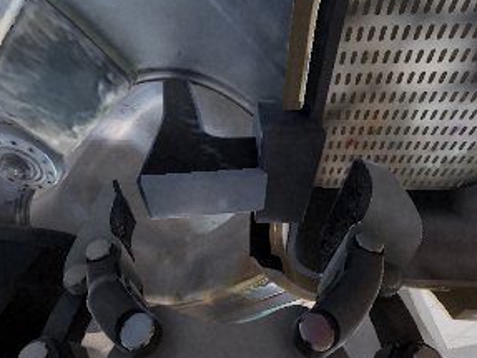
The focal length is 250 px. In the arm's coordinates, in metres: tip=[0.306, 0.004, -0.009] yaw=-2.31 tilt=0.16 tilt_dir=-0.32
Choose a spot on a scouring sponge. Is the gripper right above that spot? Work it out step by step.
Scouring sponge: pixel (35, 90)
Going straight down, the gripper lands at: (232, 155)
Offset right in the picture ≈ -0.169 m
Offset up in the picture ≈ 0.013 m
Picture right, in the arm's axes = (cos(yaw), sin(yaw)) = (cos(-2.31), sin(-2.31)) = (-0.674, -0.739)
Picture up, in the arm's axes = (-sin(yaw), cos(yaw)) = (0.739, -0.674)
Move = offset right × picture right + offset up × picture up = -0.169 × (-0.674, -0.739) + 0.013 × (0.739, -0.674) = (0.124, 0.116) m
Goal = tip + move = (0.306, 0.004) + (0.124, 0.116) = (0.430, 0.120) m
Distance to move = √(0.124² + 0.116²) = 0.170 m
Lined up (within 0.02 m)? 0.170 ≥ 0.02, so no
